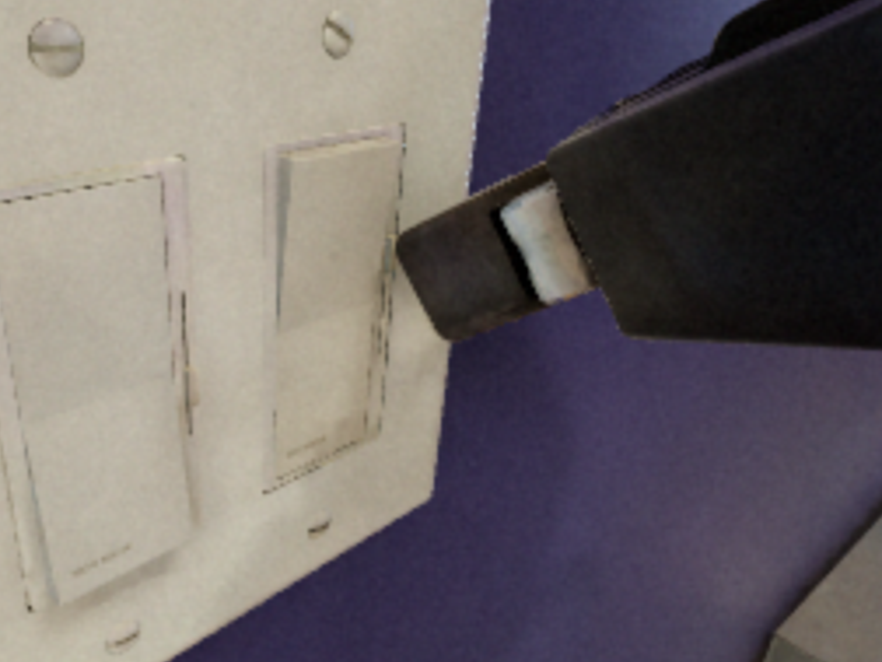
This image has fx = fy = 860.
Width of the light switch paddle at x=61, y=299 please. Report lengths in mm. 23 millimeters.
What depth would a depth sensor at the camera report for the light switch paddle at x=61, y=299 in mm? 113 millimeters.
